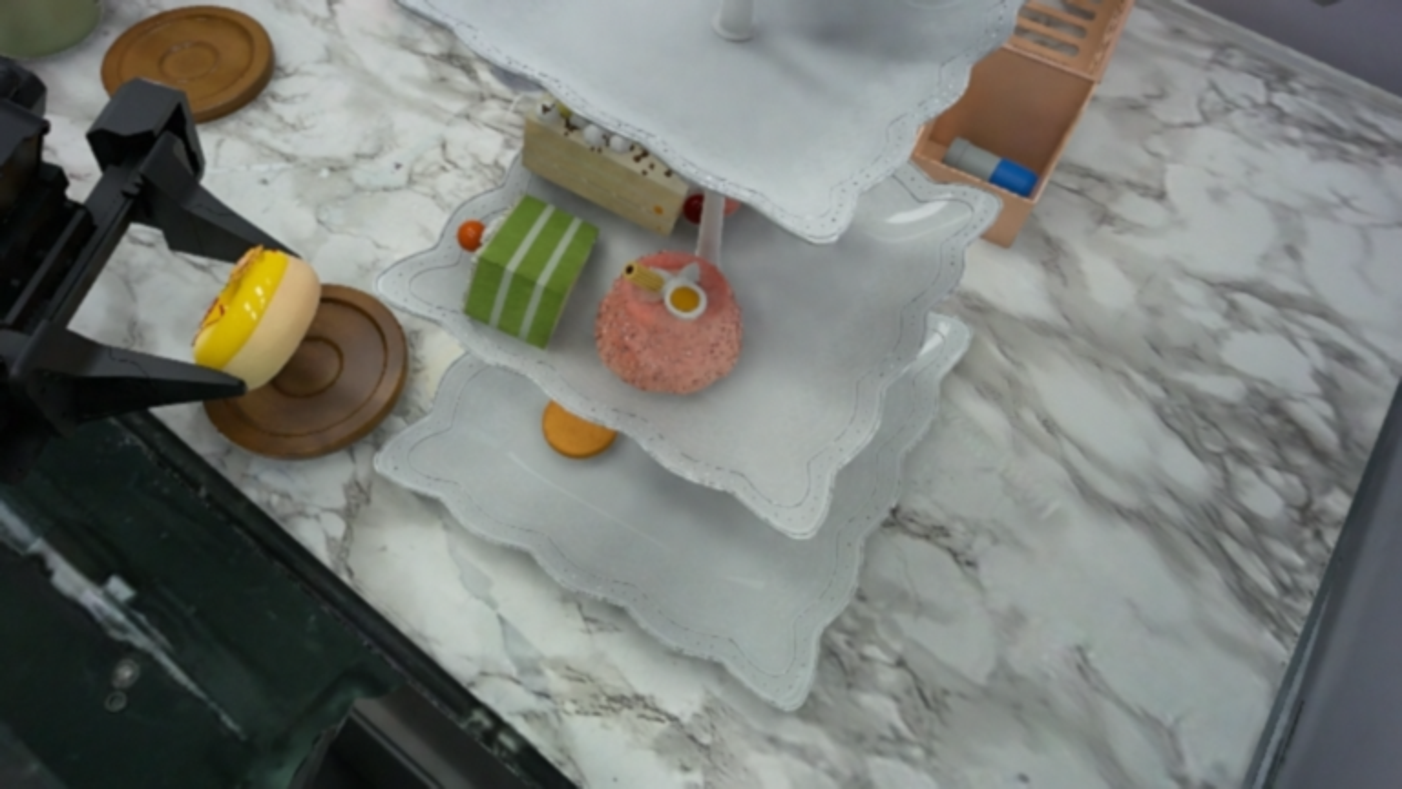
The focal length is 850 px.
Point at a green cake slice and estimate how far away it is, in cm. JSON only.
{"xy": [544, 238], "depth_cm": 33.9}
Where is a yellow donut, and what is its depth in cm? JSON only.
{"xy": [261, 324], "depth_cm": 36.3}
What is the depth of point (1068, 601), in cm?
43.9
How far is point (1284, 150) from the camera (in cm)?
60.5
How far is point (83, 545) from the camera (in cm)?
42.8
